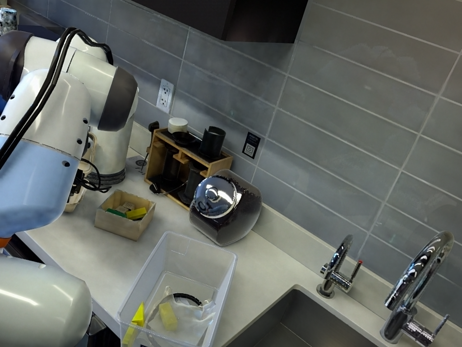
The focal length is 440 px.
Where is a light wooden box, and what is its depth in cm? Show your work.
Location: (120, 222)
Endpoints: (99, 205), (149, 223)
Apparent size = sqrt((149 - 99)^2 + (223 - 205)^2) = 53 px
Physical size ≈ 15.8 cm
Depth = focal length * physical size / apparent size = 440 * 15.8 / 53 = 131.2 cm
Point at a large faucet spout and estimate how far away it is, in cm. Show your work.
Location: (445, 241)
Endpoints: (394, 311), (447, 230)
Apparent size = sqrt((447 - 394)^2 + (311 - 230)^2) = 97 px
Physical size ≈ 20.8 cm
Depth = focal length * physical size / apparent size = 440 * 20.8 / 97 = 94.4 cm
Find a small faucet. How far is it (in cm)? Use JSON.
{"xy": [334, 276], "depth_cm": 121.6}
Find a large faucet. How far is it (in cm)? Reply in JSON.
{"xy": [400, 326], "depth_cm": 112.6}
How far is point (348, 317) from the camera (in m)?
1.199
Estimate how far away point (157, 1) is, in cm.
105.8
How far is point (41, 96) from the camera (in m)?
0.516
